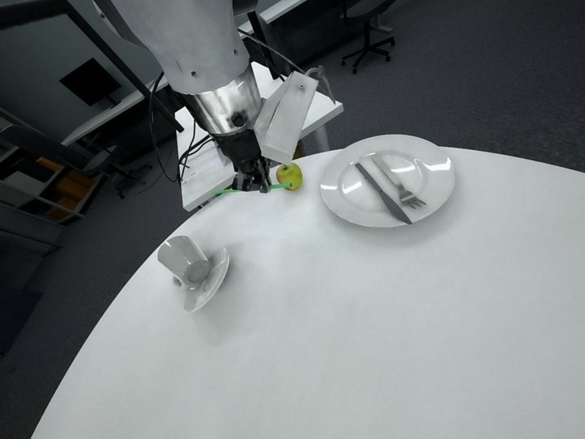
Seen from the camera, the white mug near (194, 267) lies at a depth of forty centimetres.
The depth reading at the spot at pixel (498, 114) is one hundred twenty-one centimetres.
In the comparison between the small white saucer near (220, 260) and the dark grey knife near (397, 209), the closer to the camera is the dark grey knife.
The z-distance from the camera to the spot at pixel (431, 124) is one hundred thirty-seven centimetres.
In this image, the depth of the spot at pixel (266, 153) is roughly twenty-one centimetres.
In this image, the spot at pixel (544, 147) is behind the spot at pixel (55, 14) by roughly forty-five centimetres.
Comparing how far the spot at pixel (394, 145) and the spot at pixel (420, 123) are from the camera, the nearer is the spot at pixel (394, 145).
